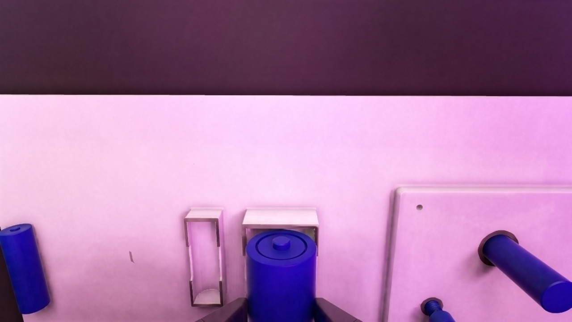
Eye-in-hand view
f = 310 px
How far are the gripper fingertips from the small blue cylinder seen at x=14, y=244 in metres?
Roughly 0.147 m

